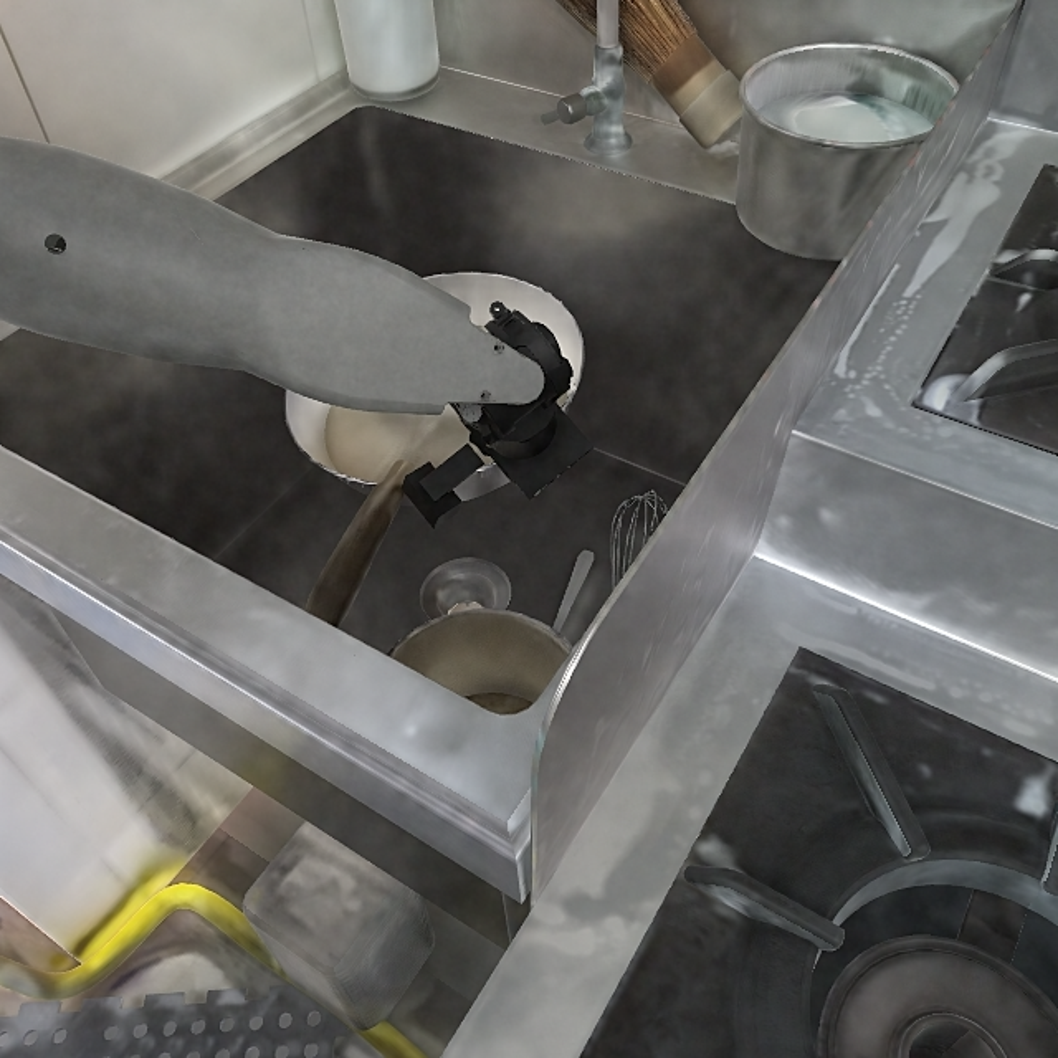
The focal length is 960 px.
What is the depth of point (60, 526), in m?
0.595
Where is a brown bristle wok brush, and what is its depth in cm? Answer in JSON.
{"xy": [705, 111], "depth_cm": 81.9}
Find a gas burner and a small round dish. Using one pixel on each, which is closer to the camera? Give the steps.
Gas burner: at (810, 777), depth ≈ 50.4 cm
Small round dish: at (445, 582), depth ≈ 101.3 cm
Depths: 50.4 < 101.3
Closer: gas burner
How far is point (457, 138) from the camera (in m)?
0.925
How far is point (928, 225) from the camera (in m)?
0.656
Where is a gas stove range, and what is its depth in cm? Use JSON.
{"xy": [792, 557], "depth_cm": 58.8}
